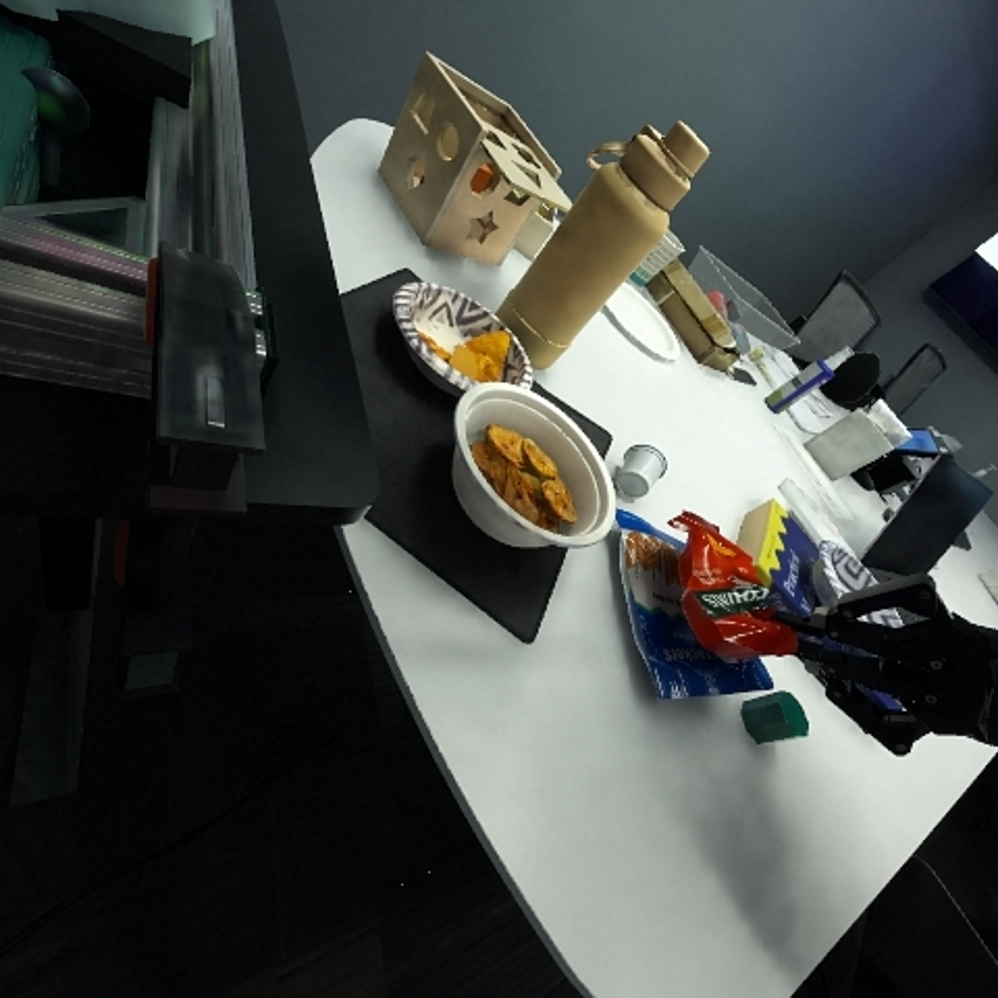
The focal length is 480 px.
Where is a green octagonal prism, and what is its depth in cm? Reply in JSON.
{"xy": [757, 714], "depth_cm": 43.3}
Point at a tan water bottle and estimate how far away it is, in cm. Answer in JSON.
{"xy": [549, 306], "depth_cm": 51.0}
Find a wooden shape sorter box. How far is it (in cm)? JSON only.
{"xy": [439, 113], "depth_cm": 53.5}
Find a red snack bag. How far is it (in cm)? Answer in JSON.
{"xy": [716, 601], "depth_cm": 36.9}
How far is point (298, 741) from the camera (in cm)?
87.7
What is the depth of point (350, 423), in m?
0.234
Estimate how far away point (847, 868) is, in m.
0.415
